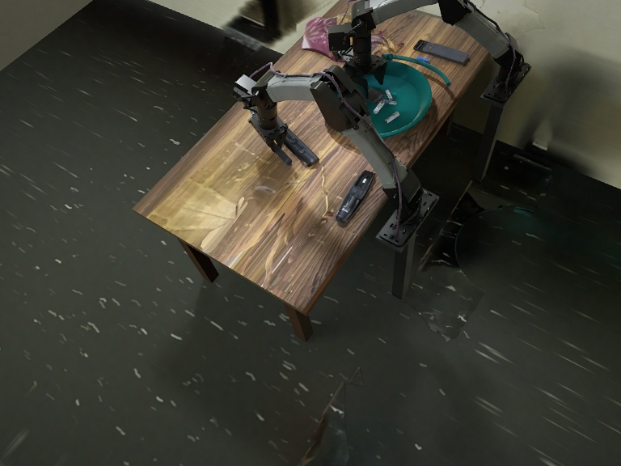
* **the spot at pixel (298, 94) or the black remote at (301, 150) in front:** The spot at pixel (298, 94)
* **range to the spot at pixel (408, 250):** 4.8 feet
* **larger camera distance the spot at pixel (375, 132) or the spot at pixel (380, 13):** The spot at pixel (380, 13)
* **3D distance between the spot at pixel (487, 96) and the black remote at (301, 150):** 2.0 feet
